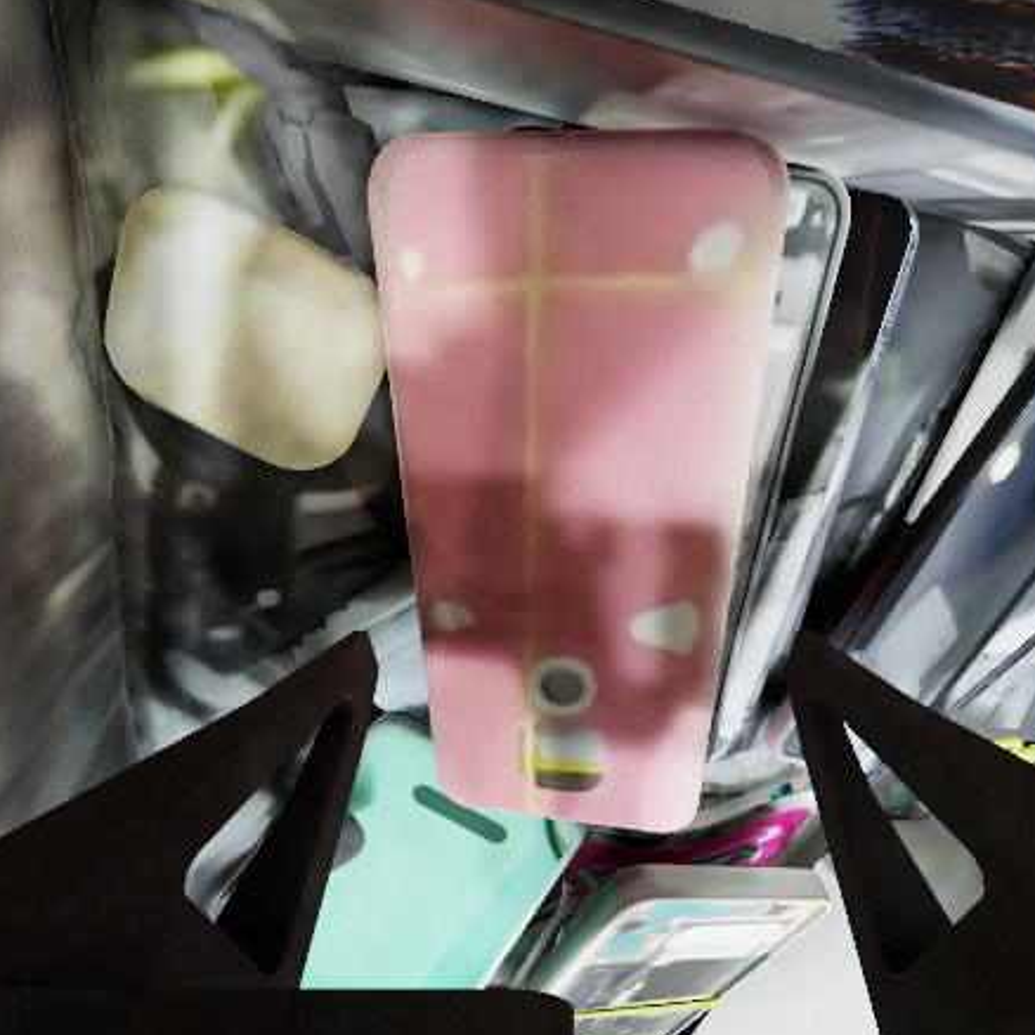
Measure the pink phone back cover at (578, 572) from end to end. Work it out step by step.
Physical size ≈ 16.5 cm
Opposite edges: (578, 129), (578, 822)
Size in pixels = 822 - 129 = 693 px
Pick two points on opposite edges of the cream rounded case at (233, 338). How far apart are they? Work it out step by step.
Physical size ≈ 4.6 cm
Opposite edges: (191, 424), (289, 229)
Size in pixels = √((289 - 191)² + (424 - 229)²) = 218 px
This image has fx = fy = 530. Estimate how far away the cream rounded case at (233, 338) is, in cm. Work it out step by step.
Depth = focal length · physical size / size in pixels = 530 · 4.6 / 218 = 11.2 cm
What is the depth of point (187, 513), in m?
0.128
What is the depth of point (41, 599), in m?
0.104
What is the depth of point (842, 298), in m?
0.125
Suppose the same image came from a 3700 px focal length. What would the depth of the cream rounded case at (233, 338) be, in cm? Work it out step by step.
Depth = focal length · physical size / size in pixels = 3700 · 4.6 / 218 = 78.1 cm
